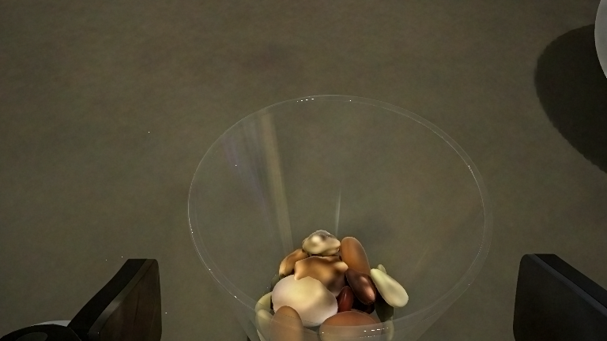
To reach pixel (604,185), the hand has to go right.
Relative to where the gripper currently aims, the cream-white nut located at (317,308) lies 5 millimeters left and 20 millimeters down.
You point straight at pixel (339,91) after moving 11 millimeters right and 46 millimeters up.
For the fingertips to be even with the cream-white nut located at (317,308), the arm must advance 24 millimeters.
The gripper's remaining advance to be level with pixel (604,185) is 106 millimeters.
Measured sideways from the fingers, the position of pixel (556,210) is 105 millimeters right.
